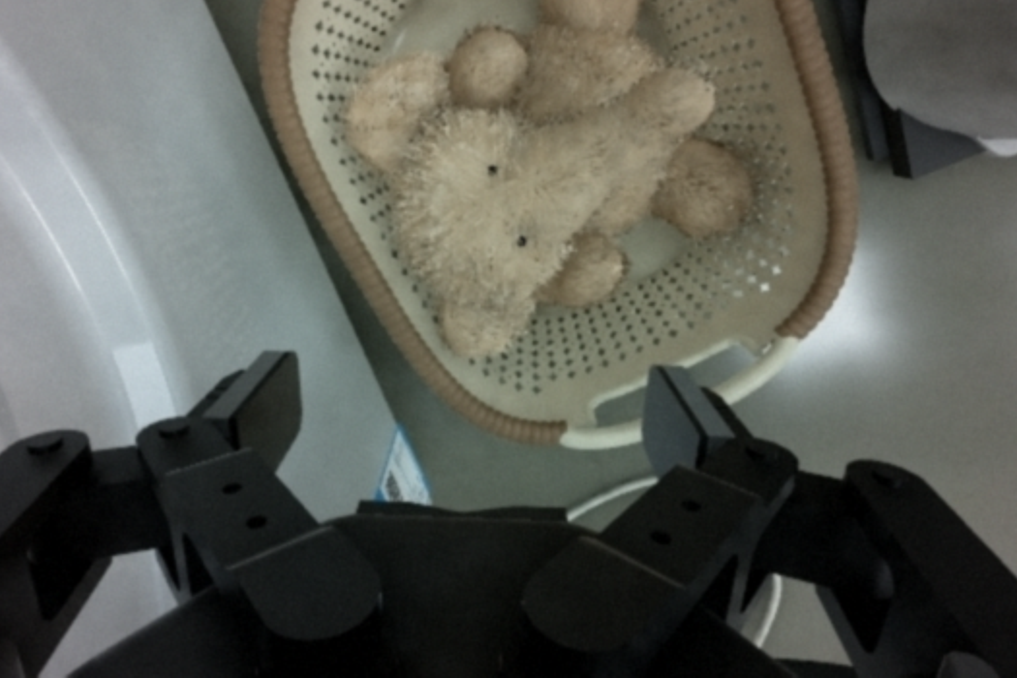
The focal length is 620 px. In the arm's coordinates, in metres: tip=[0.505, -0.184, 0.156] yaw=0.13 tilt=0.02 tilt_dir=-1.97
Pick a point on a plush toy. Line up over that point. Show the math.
Plush toy: at (460, 136)
Where the gripper would land: (486, 244)
Gap right in the image ≈ -0.016 m
Gap up in the image ≈ 0.049 m
Image right, in the arm's axes = (cos(yaw), sin(yaw)) = (cos(0.13), sin(0.13)) = (0.992, 0.130)
Image up, in the arm's axes = (-sin(yaw), cos(yaw)) = (-0.130, 0.992)
Move = gap right * image right + gap up * image up = -0.016 * (0.992, 0.130) + 0.049 * (-0.130, 0.992) = (-0.022, 0.047) m
Goal = tip + move = (0.505, -0.184) + (-0.022, 0.047) = (0.483, -0.137) m
Length of the move = sqrt((-0.022)^2 + 0.047^2) = 0.052 m
Lined up before moving (within 0.02 m)? 0.052 >= 0.02, so no
